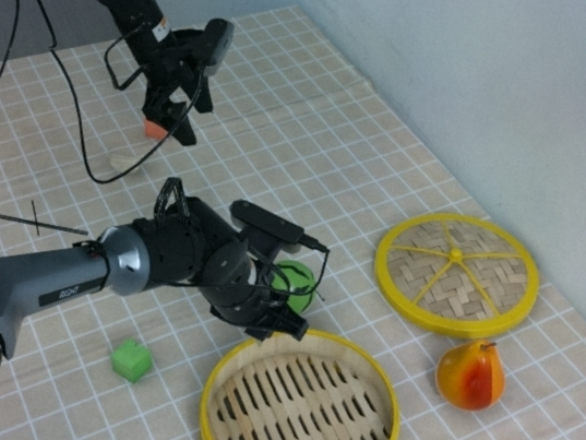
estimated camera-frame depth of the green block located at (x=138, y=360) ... 97.2 cm
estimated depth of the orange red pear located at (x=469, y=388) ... 93.7 cm
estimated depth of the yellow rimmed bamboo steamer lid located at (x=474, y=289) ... 108.1 cm
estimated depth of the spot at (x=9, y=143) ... 129.9 cm
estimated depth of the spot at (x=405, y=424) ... 96.3 cm
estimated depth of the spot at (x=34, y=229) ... 116.4 cm
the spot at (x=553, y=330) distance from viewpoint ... 107.5 cm
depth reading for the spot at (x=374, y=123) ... 137.6 cm
